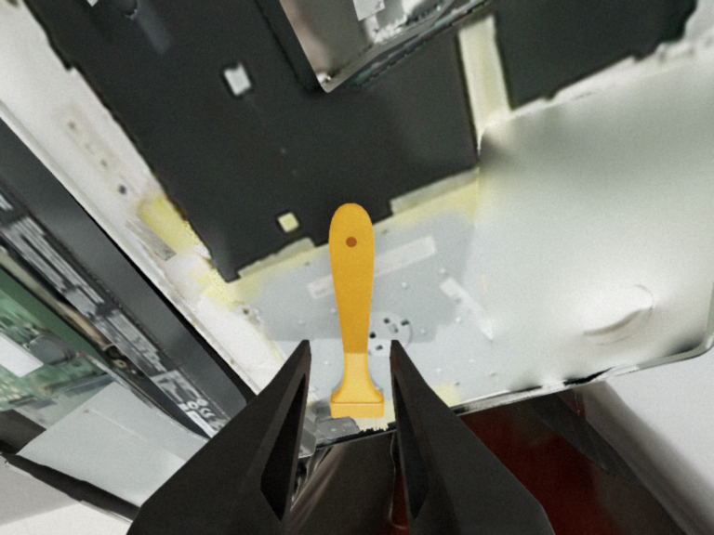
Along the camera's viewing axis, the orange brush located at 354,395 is 0.143 metres out.
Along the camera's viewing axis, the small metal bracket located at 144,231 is 0.105 metres out.
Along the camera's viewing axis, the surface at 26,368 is 0.142 metres out.
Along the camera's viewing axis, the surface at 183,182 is 0.100 metres out.
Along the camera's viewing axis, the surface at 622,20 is 0.078 metres out.
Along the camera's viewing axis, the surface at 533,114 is 0.089 metres out.
